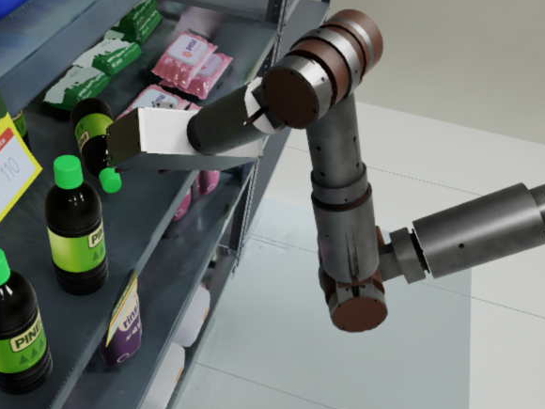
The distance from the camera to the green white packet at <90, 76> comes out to forty-one inches.
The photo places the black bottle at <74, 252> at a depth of twenty-five inches.
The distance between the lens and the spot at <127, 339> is forty inches.
